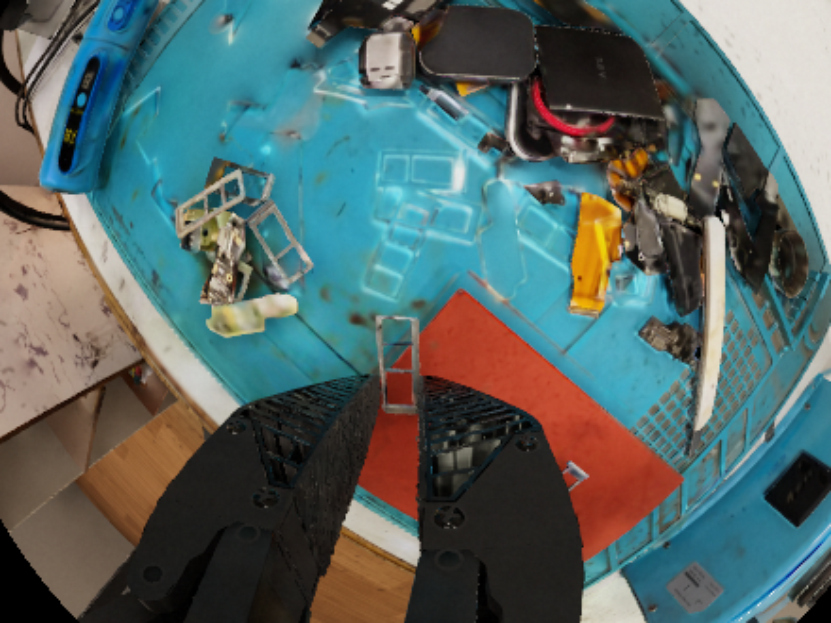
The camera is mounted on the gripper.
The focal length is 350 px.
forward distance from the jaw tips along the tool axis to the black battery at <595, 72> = 0.9 cm
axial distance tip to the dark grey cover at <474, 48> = 1.3 cm
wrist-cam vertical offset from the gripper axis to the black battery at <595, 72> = Up 11.6 cm
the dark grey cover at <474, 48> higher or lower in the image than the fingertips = Higher
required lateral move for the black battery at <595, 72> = Right
